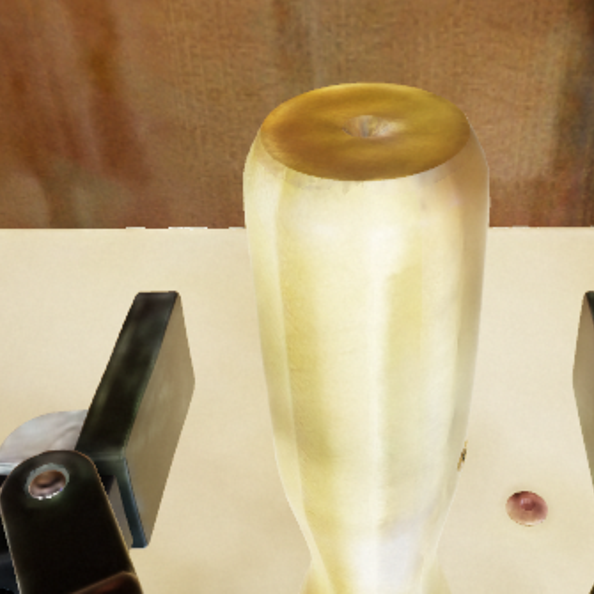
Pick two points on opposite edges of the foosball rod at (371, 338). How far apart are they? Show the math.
Actual span ≈ 3.3 cm
Opposite edges: (259, 338), (478, 338)
Apparent span = 478 - 259 = 219 px
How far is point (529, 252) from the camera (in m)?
0.428
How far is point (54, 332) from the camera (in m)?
0.380
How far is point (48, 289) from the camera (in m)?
0.404
